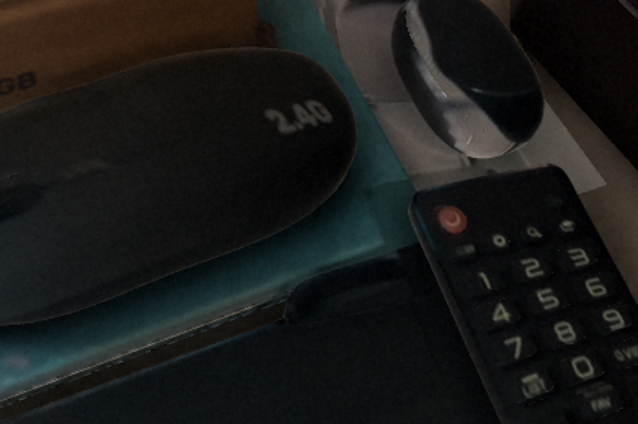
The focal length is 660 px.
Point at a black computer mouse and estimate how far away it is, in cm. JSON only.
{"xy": [184, 158], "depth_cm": 14.6}
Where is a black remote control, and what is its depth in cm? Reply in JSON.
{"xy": [590, 363], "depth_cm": 15.6}
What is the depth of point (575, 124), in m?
0.229
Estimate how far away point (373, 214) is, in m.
0.183
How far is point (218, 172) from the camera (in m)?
0.147
